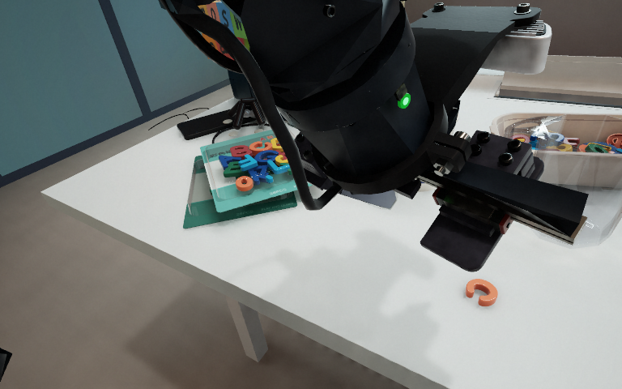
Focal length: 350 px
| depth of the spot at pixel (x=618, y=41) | 0.605 m |
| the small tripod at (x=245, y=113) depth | 0.629 m |
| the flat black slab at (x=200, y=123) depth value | 0.651 m |
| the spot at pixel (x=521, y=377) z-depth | 0.232 m |
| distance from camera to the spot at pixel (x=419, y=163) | 0.143 m |
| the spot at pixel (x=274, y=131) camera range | 0.109 m |
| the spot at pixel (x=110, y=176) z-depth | 0.532 m |
